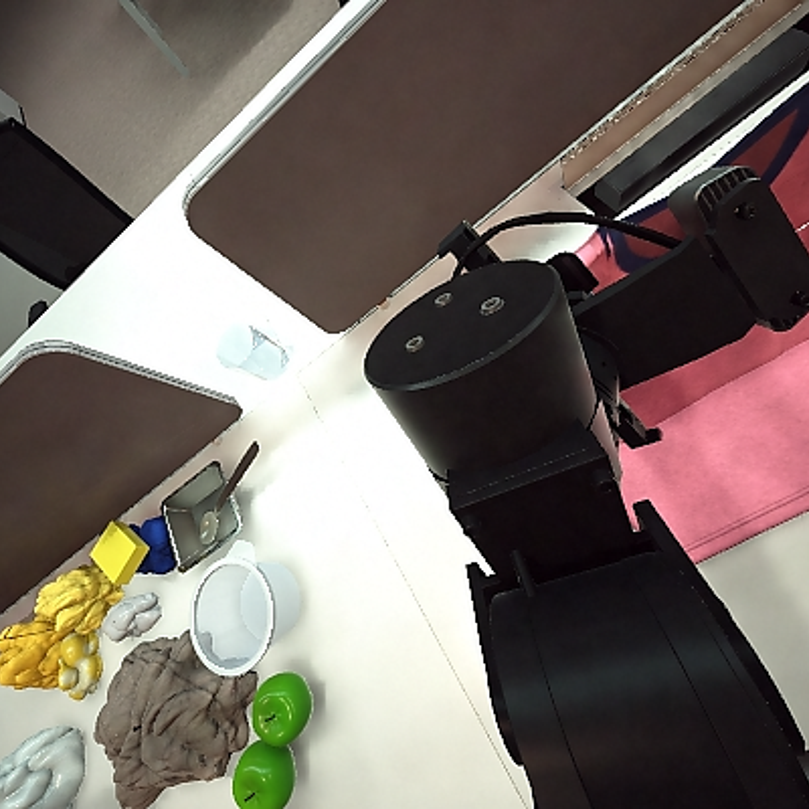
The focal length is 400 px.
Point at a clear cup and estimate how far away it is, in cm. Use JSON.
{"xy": [255, 344], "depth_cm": 62.0}
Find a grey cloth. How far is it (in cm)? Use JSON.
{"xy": [183, 737], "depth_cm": 56.0}
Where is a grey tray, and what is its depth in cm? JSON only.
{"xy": [193, 496], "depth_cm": 71.3}
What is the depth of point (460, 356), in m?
0.097
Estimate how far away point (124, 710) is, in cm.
59.5
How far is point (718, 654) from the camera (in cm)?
7.9
